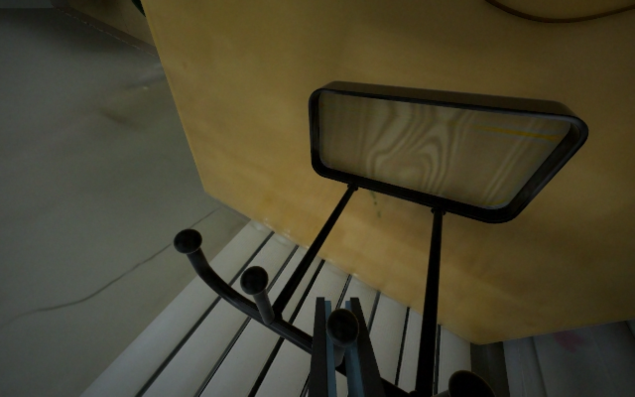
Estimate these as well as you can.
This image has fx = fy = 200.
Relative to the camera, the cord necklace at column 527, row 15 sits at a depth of 6.0 in.
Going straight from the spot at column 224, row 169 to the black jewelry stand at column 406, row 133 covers 16.5 in.
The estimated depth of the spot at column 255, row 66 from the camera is 11.1 in.
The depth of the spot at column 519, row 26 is 6.3 in.
